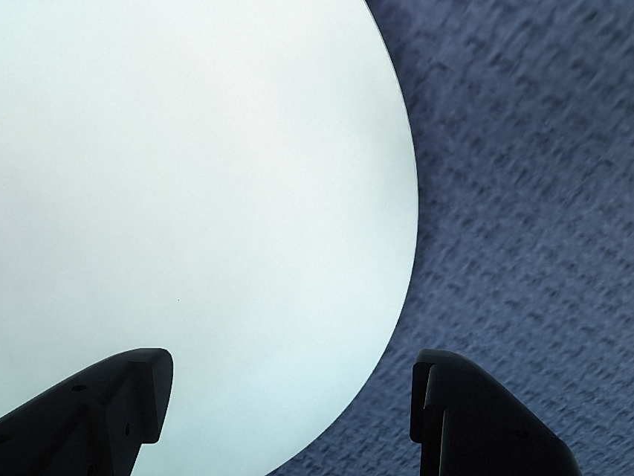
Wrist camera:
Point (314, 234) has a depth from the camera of 6.8 inches.
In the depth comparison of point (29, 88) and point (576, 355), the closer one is point (29, 88).
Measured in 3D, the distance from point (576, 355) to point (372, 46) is 5.6 inches.
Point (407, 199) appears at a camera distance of 6.1 inches.
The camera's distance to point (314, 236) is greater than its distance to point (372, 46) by 1.6 inches.
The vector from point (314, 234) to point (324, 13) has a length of 2.5 inches.
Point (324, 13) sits 5.2 inches from the camera.
